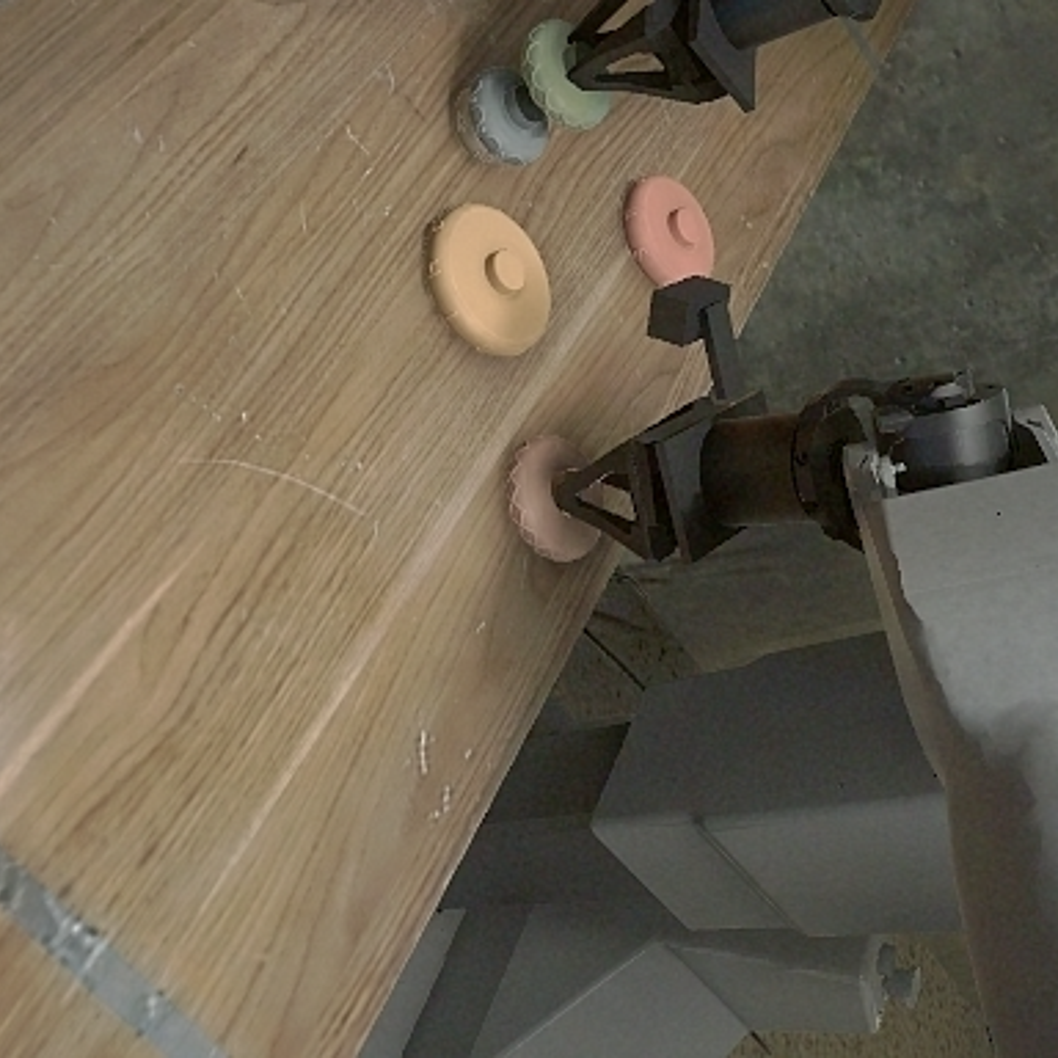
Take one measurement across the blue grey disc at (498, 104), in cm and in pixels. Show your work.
Actual span ≈ 6.0 cm
Endpoints: (479, 72), (532, 159)
Span in pixels = √((532 - 479)² + (159 - 72)²) = 102 px
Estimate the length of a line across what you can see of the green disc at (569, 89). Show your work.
Actual span ≈ 6.5 cm
Endpoints: (540, 23), (586, 128)
Span in pixels = √((586 - 540)² + (128 - 23)²) = 115 px
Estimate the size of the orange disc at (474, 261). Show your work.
Actual span ≈ 9.2 cm
Endpoints: (444, 215), (531, 346)
Span in pixels = √((531 - 444)² + (346 - 215)²) = 157 px
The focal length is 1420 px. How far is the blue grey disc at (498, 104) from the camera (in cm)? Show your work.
Distance from the camera = focal length × actual span / span in pixels = 1420 × 6.0 / 102 = 83.5 cm
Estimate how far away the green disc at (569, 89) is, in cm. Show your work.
Distance from the camera = focal length × actual span / span in pixels = 1420 × 6.5 / 115 = 80.3 cm
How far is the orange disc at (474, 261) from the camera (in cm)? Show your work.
Distance from the camera = focal length × actual span / span in pixels = 1420 × 9.2 / 157 = 83.2 cm
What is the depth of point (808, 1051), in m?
2.267
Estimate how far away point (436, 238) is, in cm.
81.7
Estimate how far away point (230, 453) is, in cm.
70.0
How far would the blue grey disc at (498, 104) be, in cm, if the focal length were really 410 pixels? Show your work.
Distance from the camera = focal length × actual span / span in pixels = 410 × 6.0 / 102 = 24.1 cm
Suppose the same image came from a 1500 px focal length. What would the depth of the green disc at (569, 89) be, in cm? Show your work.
Distance from the camera = focal length × actual span / span in pixels = 1500 × 6.5 / 115 = 84.8 cm
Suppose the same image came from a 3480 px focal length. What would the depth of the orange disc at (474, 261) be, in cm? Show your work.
Distance from the camera = focal length × actual span / span in pixels = 3480 × 9.2 / 157 = 203.9 cm
